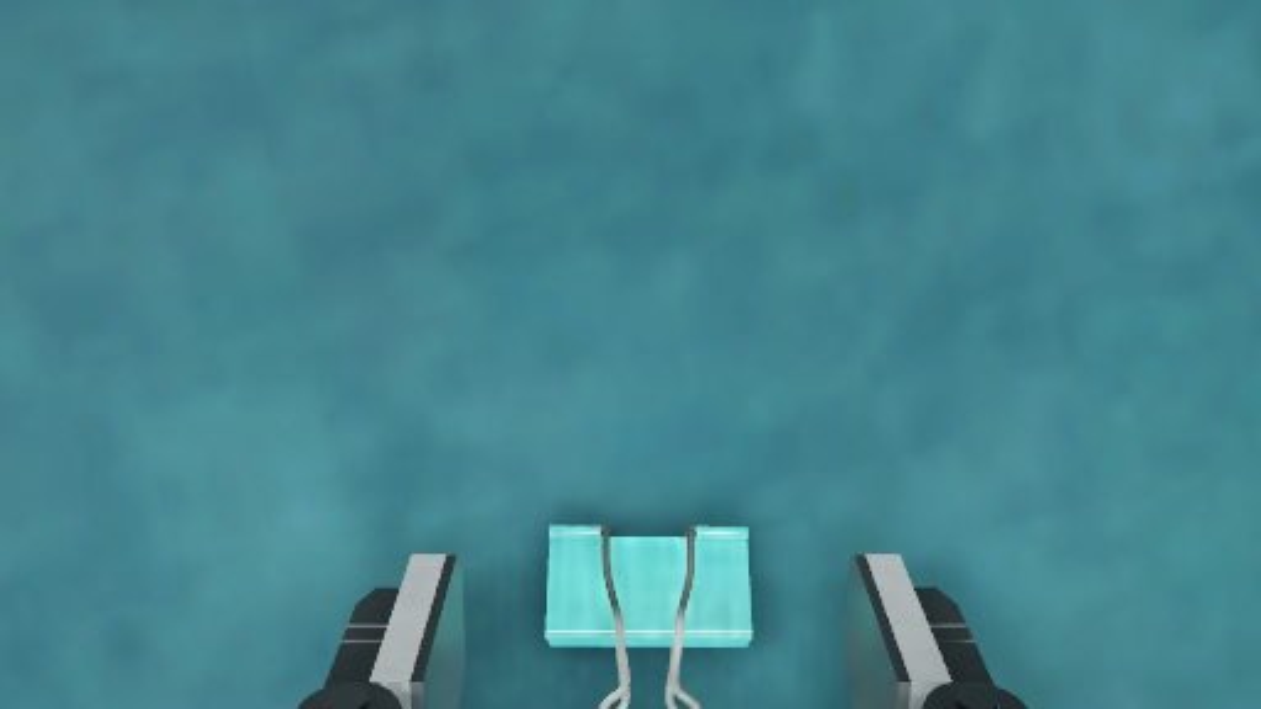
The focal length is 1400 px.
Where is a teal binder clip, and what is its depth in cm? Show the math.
Location: (646, 584)
Edges: (546, 616), (751, 616)
Span in the image = 751 − 546 = 205 px
Physical span ≈ 3.1 cm
Depth = focal length × physical span / span in the image = 1400 × 3.1 / 205 = 21.2 cm
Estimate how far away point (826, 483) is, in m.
0.226
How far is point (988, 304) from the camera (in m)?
0.224
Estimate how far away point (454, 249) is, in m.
0.223
